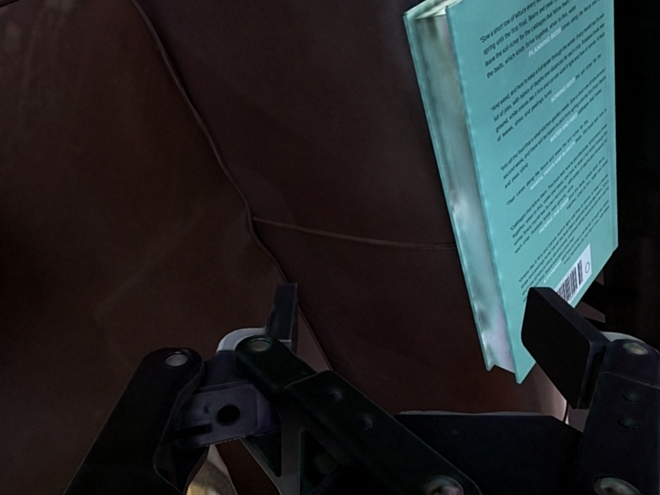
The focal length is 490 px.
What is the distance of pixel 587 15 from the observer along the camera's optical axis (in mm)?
275

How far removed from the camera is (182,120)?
0.364 meters

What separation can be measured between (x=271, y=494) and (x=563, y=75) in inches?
17.14

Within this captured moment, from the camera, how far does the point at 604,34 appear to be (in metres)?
0.295

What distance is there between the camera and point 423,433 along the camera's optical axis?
93 mm

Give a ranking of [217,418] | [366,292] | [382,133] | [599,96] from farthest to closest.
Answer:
[366,292], [599,96], [382,133], [217,418]

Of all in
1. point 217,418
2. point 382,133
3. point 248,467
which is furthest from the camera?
point 248,467

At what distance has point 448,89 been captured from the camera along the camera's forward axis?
8.86 inches

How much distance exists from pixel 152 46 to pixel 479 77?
0.764 ft

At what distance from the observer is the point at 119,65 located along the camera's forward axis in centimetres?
32.1

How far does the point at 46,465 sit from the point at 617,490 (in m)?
0.340

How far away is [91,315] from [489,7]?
28.8cm

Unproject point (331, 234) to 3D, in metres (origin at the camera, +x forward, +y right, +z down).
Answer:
(0.376, 0.001, -0.010)

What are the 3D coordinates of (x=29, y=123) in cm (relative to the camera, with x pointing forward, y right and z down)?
(28.6, -17.7, -7.3)

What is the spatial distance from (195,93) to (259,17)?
108 mm

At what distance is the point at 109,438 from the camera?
8.6 centimetres

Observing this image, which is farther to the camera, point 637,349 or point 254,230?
point 254,230

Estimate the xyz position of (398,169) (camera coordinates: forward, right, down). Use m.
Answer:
(0.297, 0.042, -0.047)

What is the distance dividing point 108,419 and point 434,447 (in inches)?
2.39

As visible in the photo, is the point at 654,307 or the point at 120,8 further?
the point at 654,307

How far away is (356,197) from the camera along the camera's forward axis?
0.331 meters

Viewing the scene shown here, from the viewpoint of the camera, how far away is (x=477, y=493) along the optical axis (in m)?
0.072
